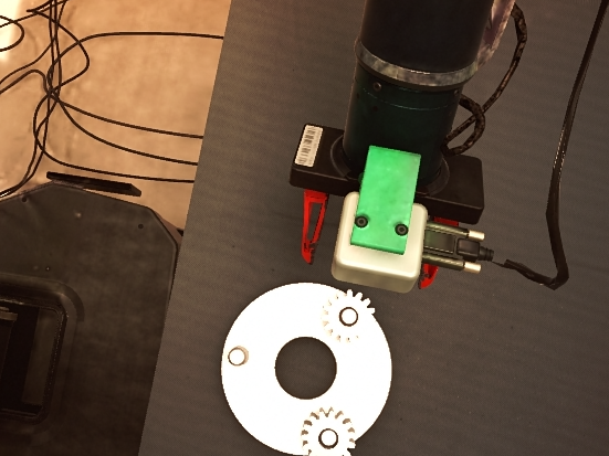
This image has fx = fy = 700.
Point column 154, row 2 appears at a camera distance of 156.5 centimetres.
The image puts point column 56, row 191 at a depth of 118.9 centimetres.
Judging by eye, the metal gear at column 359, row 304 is 54.5 centimetres from the camera.
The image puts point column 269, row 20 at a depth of 61.2 centimetres.
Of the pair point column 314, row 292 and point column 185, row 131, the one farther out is point column 185, row 131.
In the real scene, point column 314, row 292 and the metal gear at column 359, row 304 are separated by 4.5 centimetres, point to point.
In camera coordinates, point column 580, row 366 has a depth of 56.9 centimetres.
